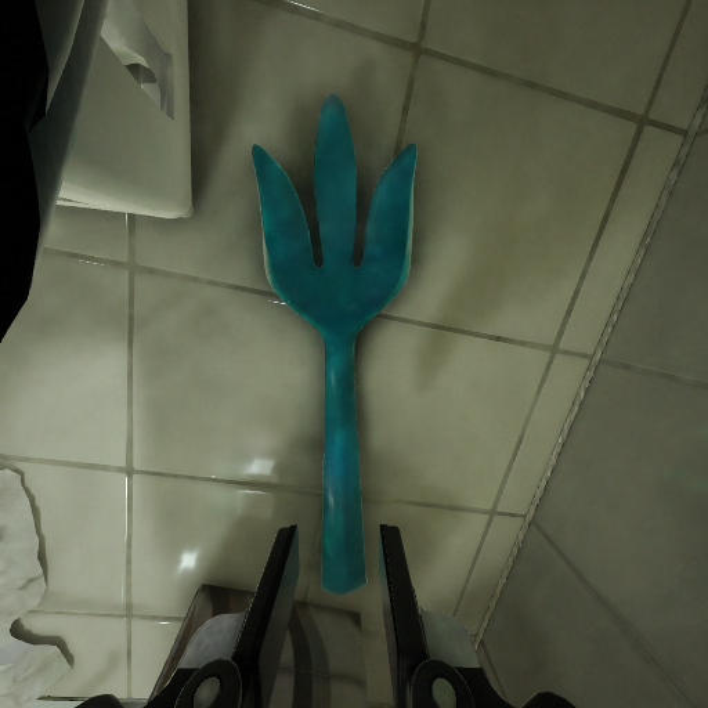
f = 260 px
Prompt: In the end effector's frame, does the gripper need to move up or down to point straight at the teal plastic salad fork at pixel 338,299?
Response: up

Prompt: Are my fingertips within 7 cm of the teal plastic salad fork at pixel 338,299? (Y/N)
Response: N

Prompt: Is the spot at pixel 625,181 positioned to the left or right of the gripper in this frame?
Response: right

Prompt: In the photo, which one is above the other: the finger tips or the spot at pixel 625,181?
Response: the spot at pixel 625,181

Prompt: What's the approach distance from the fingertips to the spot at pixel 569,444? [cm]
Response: 6 cm

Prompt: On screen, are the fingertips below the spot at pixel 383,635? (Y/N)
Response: N

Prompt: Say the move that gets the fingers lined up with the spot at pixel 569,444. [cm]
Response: right by 13 cm; up by 1 cm

